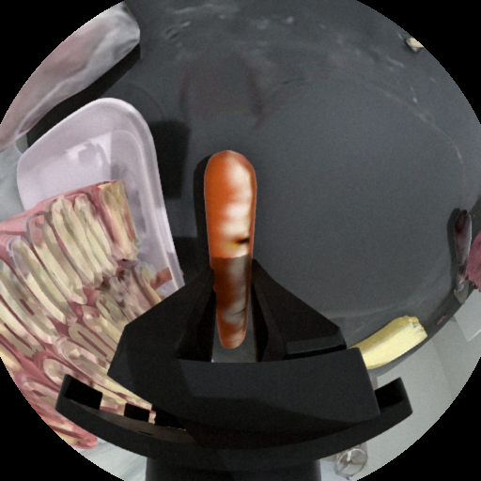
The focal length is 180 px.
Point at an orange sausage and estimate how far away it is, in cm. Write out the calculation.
Location: (228, 257)
Endpoints: (208, 249), (252, 249)
Span in the image = 252 - 208 = 44 px
Physical span ≈ 2.3 cm
Depth = focal length × physical span / span in the image = 180 × 2.3 / 44 = 9.4 cm
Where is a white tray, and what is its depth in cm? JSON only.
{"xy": [115, 143], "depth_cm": 8.1}
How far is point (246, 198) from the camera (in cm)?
7.5
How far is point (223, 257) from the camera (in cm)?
8.7
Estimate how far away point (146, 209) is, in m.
0.104
